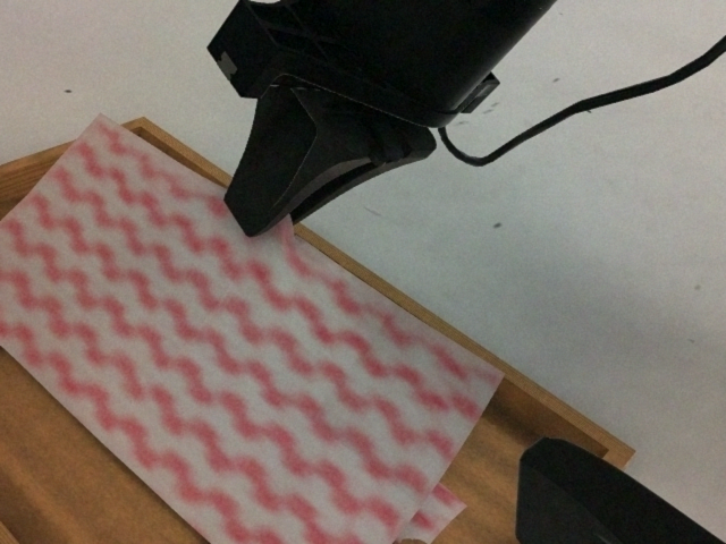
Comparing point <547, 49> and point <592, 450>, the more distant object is point <547, 49>.
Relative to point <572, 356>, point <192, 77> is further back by 6.4 inches.
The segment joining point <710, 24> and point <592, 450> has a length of 24.8 inches.
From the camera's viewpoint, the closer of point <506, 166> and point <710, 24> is point <506, 166>.
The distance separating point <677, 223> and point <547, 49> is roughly 9.9 inches.
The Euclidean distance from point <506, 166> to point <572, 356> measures 6.9 inches.
